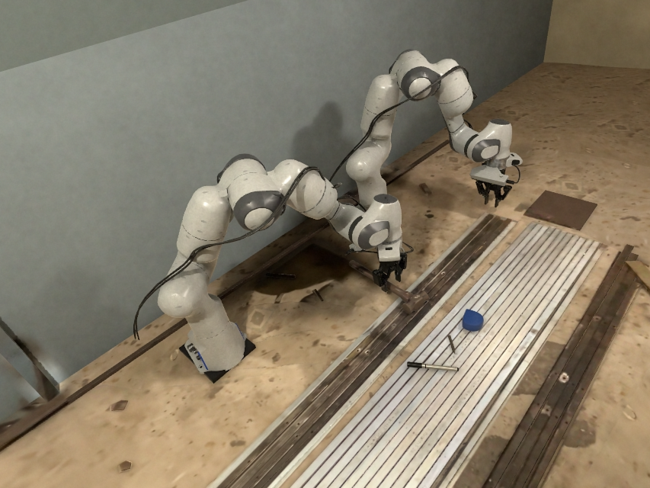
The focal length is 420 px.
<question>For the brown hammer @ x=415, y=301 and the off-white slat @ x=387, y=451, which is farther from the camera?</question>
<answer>the brown hammer</answer>
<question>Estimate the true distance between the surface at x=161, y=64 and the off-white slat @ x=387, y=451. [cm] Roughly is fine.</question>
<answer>124 centimeters</answer>
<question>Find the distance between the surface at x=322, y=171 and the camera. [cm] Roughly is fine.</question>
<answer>188 centimeters</answer>
